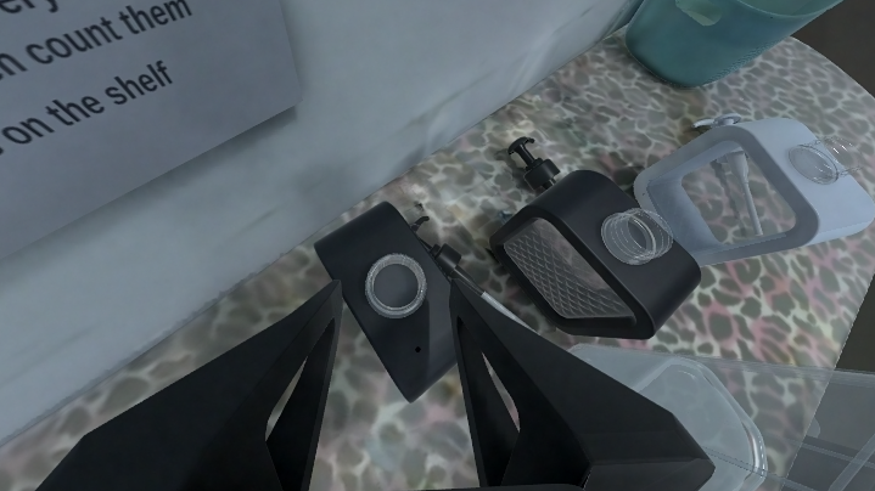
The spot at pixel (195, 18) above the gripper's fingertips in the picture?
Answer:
yes
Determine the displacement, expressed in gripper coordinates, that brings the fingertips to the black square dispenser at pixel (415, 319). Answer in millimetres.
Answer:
right 9 / down 26 / forward 10
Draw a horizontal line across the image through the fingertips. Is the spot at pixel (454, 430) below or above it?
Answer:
below
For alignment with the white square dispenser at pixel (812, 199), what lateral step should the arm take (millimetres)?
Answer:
right 271
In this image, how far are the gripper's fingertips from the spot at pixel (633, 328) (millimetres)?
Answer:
146
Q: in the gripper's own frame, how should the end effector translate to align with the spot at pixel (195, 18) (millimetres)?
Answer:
left 59 / up 97
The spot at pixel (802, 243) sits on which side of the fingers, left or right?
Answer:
right
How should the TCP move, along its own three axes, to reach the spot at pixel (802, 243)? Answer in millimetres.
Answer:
right 271 / down 19 / forward 56
